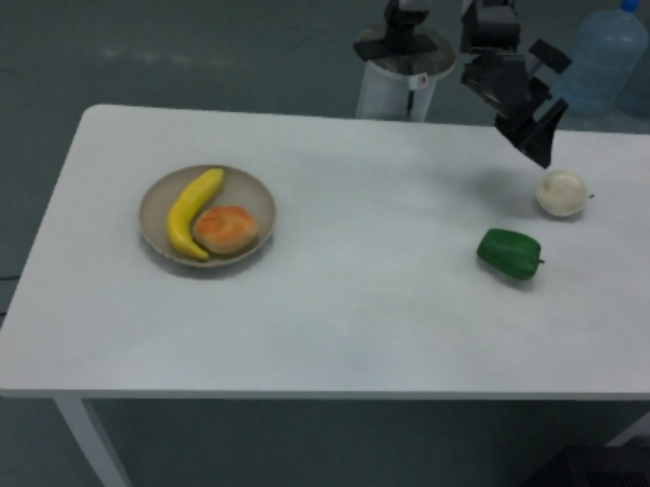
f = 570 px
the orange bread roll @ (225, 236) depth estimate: 87.5 centimetres.
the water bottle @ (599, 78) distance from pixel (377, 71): 153.9 centimetres.
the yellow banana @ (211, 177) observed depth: 96.1 centimetres.
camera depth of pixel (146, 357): 77.8 centimetres.
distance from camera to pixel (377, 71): 130.9 centimetres.
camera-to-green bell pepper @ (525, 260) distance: 90.1 centimetres.
